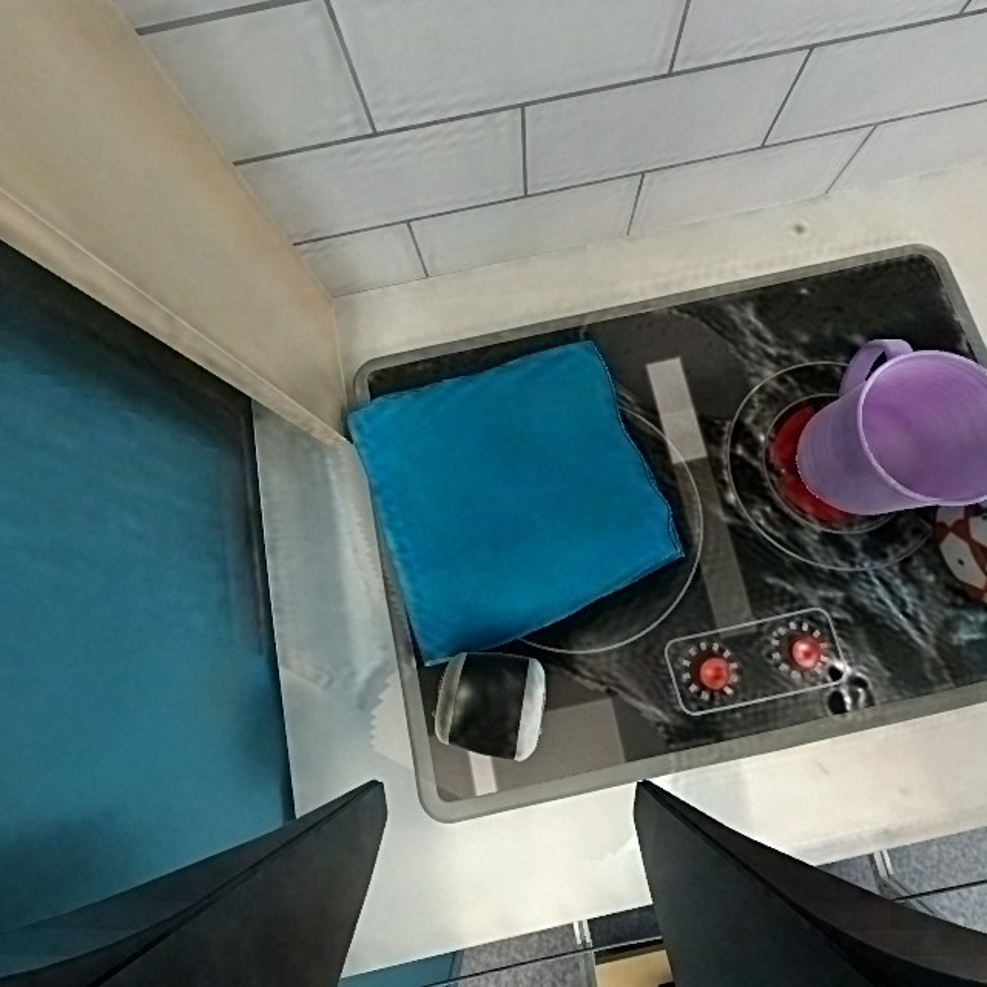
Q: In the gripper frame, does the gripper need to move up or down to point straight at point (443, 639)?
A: down
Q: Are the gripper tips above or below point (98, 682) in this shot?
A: below
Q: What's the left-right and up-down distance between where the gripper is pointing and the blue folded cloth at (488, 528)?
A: 0.4 in left / 0.9 in up
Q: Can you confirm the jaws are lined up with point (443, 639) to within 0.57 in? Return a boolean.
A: false
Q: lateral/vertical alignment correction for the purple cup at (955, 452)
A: 6.1 in right / 2.2 in up
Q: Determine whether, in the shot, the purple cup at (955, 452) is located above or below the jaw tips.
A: above
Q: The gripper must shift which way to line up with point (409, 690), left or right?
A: left
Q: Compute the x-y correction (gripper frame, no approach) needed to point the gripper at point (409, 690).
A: 1.7 in left / 1.4 in down
